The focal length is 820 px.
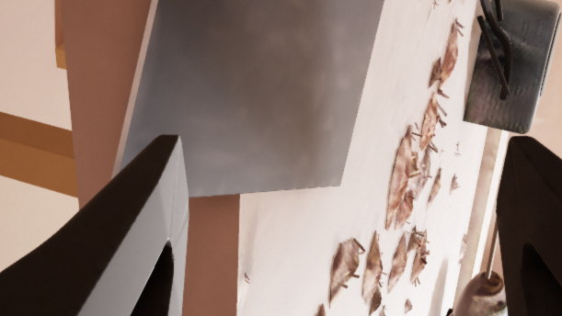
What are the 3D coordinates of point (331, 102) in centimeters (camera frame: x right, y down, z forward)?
(1.3, -1.4, 20.9)

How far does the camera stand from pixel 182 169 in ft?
0.375

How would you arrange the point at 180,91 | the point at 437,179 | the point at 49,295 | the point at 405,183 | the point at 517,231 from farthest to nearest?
the point at 437,179 → the point at 405,183 → the point at 180,91 → the point at 517,231 → the point at 49,295

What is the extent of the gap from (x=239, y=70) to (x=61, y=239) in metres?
0.072

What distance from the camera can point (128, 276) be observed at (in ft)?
0.276

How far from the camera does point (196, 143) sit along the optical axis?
138 millimetres

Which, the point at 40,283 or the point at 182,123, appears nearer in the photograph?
the point at 40,283

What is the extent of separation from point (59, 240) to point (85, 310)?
0.013m

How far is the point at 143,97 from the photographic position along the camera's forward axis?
0.118m

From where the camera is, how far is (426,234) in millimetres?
451

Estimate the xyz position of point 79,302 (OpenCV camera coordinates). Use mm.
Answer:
(-17, 12, 70)

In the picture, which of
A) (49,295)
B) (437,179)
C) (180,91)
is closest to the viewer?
(49,295)

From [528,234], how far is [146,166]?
48mm

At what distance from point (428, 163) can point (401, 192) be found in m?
0.063

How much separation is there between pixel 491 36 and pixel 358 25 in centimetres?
28.3

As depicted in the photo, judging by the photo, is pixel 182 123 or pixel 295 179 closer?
pixel 182 123

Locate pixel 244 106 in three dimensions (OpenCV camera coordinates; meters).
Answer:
(-0.007, -0.010, 0.154)

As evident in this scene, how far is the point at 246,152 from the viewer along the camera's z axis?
161 millimetres

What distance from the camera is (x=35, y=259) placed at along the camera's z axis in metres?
0.077

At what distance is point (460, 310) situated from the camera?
613mm

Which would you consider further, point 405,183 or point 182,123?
point 405,183

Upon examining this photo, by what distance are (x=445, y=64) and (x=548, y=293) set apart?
27.8cm

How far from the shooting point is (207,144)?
0.142 m
